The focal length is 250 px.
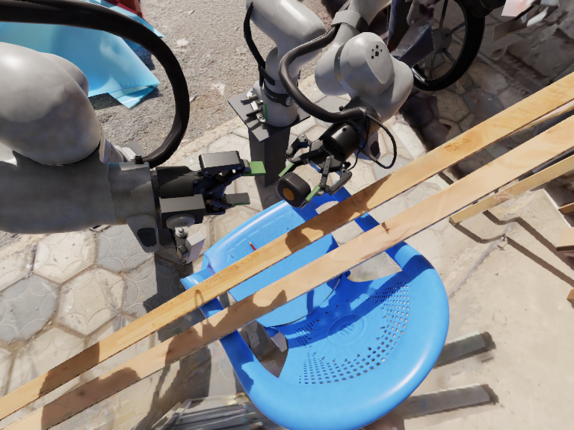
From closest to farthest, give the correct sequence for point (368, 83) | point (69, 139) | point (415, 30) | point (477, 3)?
point (69, 139)
point (368, 83)
point (477, 3)
point (415, 30)

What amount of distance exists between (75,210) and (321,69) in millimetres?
521

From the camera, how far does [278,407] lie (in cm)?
47.1

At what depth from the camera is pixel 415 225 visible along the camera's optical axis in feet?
1.766

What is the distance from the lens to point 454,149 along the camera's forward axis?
1.943 feet

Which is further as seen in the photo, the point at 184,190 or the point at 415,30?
the point at 415,30

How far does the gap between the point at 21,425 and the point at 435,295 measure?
3.589ft

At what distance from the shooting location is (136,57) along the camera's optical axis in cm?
159.7

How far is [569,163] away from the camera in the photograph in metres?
1.051

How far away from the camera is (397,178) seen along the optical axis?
1.965 feet

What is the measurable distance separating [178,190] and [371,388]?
0.460 meters

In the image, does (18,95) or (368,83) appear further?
(368,83)

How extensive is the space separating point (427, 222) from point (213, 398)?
1062 millimetres

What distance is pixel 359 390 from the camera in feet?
1.463

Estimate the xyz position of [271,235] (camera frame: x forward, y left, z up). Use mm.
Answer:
(914, 55, -74)

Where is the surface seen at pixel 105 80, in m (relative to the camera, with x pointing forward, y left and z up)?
(1.573, 1.132, 0.834)

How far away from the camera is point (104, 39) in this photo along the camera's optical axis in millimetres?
1517
